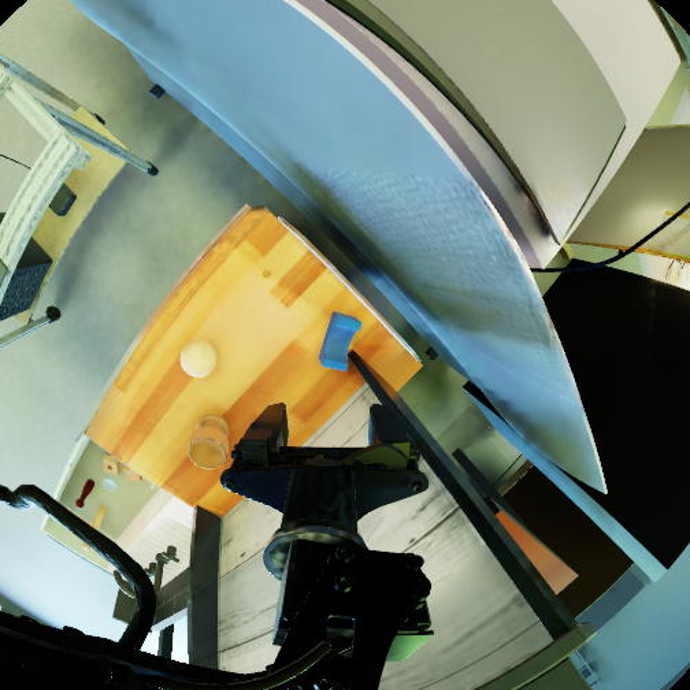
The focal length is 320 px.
**Question:** Shift the hand to face the pale wooden goblet @ (210,431): how much over and up or down? Answer in mm.
**Answer:** 142 millimeters to the left, 86 millimeters down

**Question:** Does reaching the pale wooden ball mean moving the hand left or right?
**Answer:** left

**Question:** Along the approach axis only, how far from the fingertips to the pale wooden goblet @ (210,431)? Answer in mm.
**Answer:** about 118 millimeters

**Question:** What horizontal-and-vertical displacement aligns the gripper with the spot at pixel (227,590)? Answer in mm.
**Answer:** 131 millimeters to the left, 269 millimeters down

**Question:** Do we move right or left to line up with the spot at pixel (169,415)?
**Answer:** left

**Question:** I'm trying to aim at the blue block @ (336,329) — tell me the sideways and up/down shift. Answer in mm.
**Answer:** 3 millimeters to the right, 20 millimeters up

**Question:** Project the fingertip-to-spot at pixel (188,393) vector onto the approach axis: how long is it? Answer in mm.
**Answer:** about 154 millimeters

**Question:** Align with the spot at pixel (188,393): left or right?
**Answer:** left

